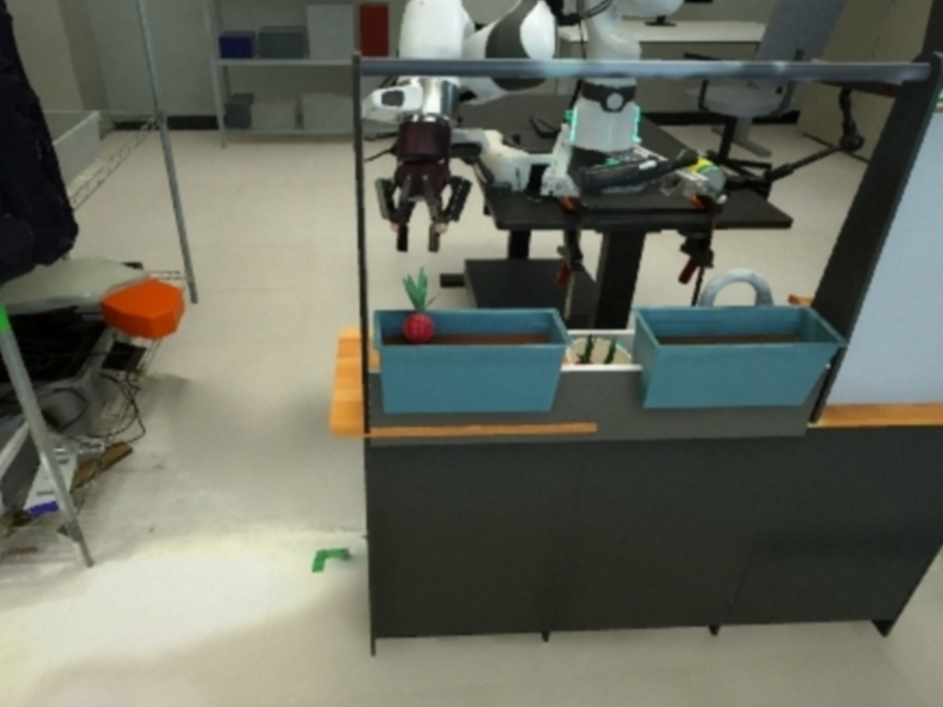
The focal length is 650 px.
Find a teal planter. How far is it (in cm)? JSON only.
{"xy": [761, 350], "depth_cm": 86.7}
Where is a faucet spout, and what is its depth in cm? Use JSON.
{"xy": [705, 300], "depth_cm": 95.3}
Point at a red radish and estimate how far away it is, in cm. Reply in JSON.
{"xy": [423, 328], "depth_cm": 88.4}
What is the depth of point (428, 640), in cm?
127.5
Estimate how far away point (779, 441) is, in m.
1.021
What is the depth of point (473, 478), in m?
1.030
